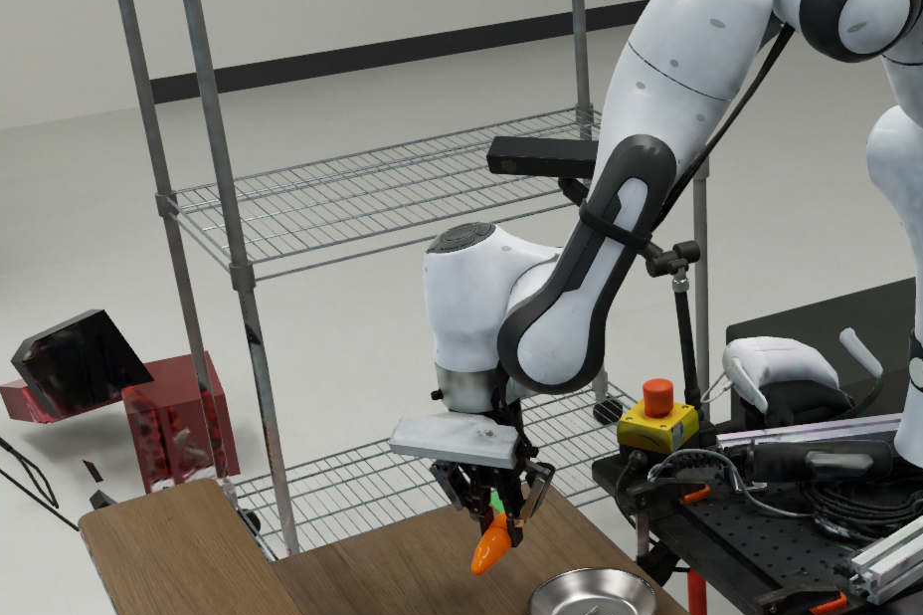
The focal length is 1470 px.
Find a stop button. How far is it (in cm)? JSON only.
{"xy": [646, 424], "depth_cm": 178.7}
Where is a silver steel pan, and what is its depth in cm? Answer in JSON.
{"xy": [611, 585], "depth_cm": 159.7}
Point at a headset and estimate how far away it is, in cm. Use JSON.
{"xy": [790, 371], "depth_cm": 182.9}
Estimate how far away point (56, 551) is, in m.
3.051
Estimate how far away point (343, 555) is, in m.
1.695
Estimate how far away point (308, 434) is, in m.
3.453
